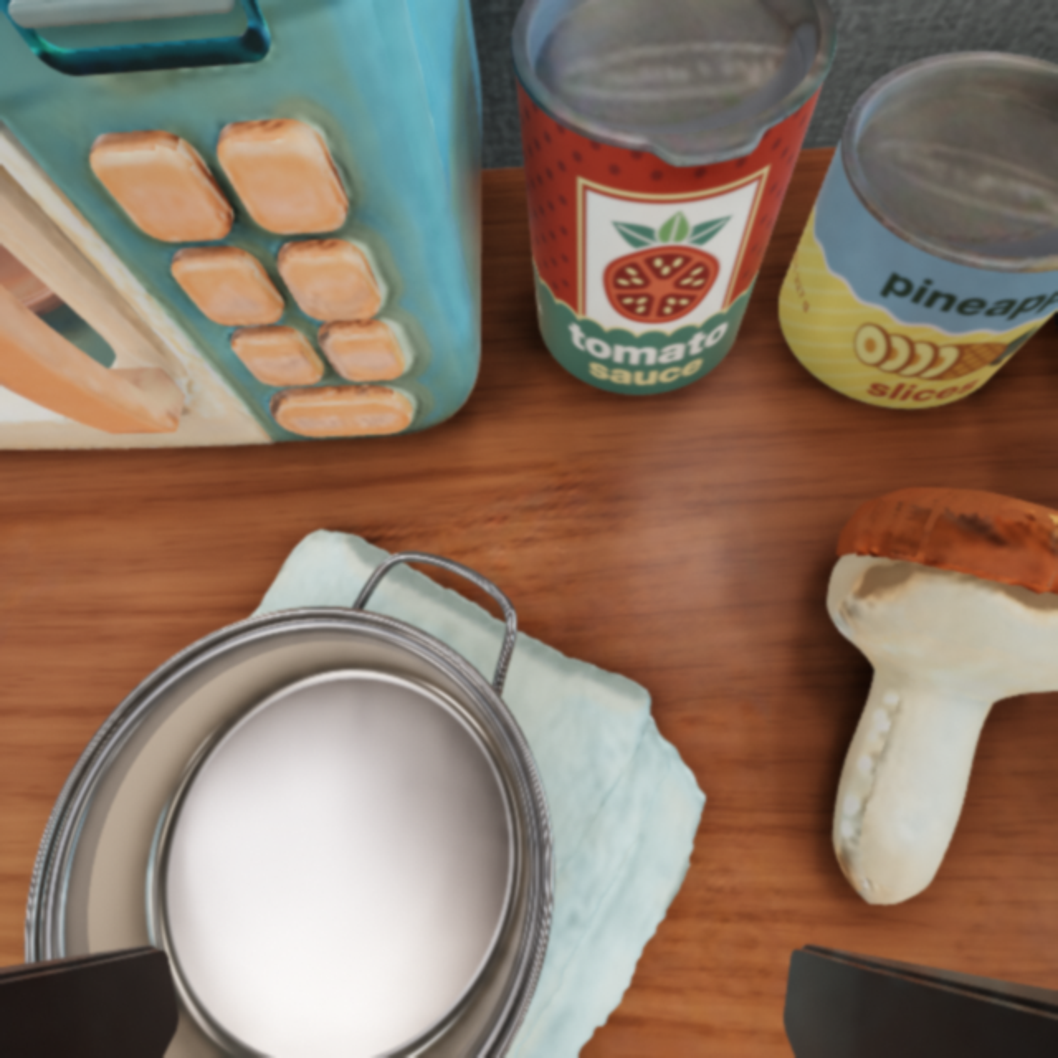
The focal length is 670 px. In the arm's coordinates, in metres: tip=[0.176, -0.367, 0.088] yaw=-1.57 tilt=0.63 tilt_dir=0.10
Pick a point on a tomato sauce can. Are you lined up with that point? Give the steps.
Tomato sauce can: at (612, 215)
Going straight down, the gripper lands at: (523, 900)
Error right in the picture ≈ 0.022 m
Error up in the picture ≈ 0.132 m
Picture right, in the arm's axes = (cos(yaw), sin(yaw)) = (cos(-1.57), sin(-1.57)) = (0.001, -1.000)
Picture up, in the arm's axes = (-sin(yaw), cos(yaw)) = (1.000, 0.001)
Move = error right × picture right + error up × picture up = 0.022 × (0.001, -1.000) + 0.132 × (1.000, 0.001) = (0.132, -0.022) m
Goal = tip + move = (0.176, -0.367) + (0.132, -0.022) = (0.308, -0.389) m
Length of the move = √(0.132² + (-0.022)²) = 0.134 m
Lined up (within 0.02 m)? 0.134 ≥ 0.02, so no
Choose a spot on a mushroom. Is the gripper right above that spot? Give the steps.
Mushroom: at (956, 640)
Going straight down, the gripper lands at: (523, 900)
Error right in the picture ≈ 0.085 m
Error up in the picture ≈ 0.048 m
Picture right, in the arm's axes = (cos(yaw), sin(yaw)) = (cos(-1.57), sin(-1.57)) = (0.001, -1.000)
Picture up, in the arm's axes = (-sin(yaw), cos(yaw)) = (1.000, 0.001)
Move = error right × picture right + error up × picture up = 0.085 × (0.001, -1.000) + 0.048 × (1.000, 0.001) = (0.048, -0.085) m
Goal = tip + move = (0.176, -0.367) + (0.048, -0.085) = (0.224, -0.452) m
Length of the move = √(0.048² + (-0.085)²) = 0.098 m
Lined up (within 0.02 m)? 0.098 ≥ 0.02, so no
